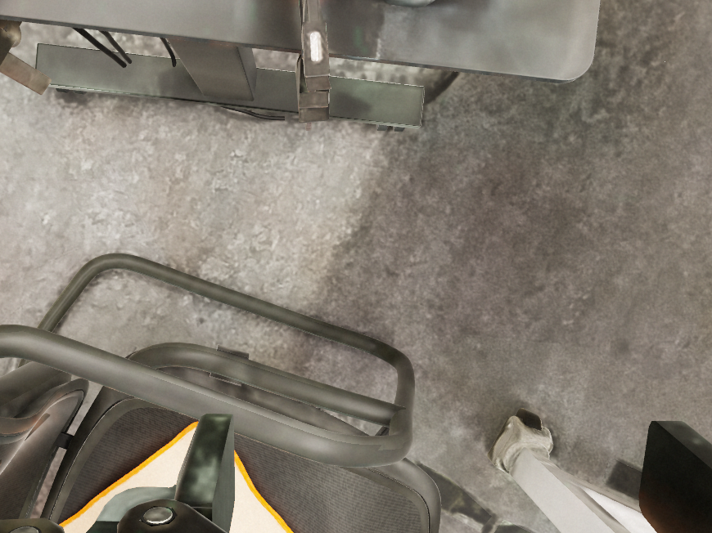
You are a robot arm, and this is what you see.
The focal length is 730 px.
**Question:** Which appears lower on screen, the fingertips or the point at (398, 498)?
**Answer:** The point at (398, 498)

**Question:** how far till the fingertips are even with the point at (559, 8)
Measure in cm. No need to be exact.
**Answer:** About 38 cm

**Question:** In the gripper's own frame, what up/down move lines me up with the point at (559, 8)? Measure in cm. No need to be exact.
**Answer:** 14 cm up

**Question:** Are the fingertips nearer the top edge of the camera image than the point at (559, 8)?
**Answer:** Nope

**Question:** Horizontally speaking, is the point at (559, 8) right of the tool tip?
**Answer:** Yep

